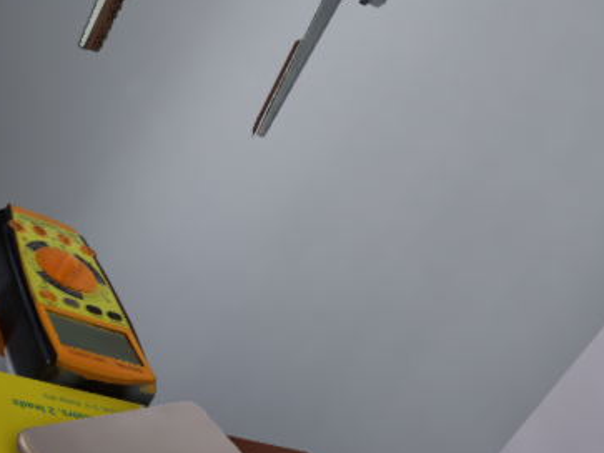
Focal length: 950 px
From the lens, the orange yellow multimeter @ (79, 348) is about 0.57m away.
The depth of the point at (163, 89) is 2.06m.
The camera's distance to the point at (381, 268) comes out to 1.48m.
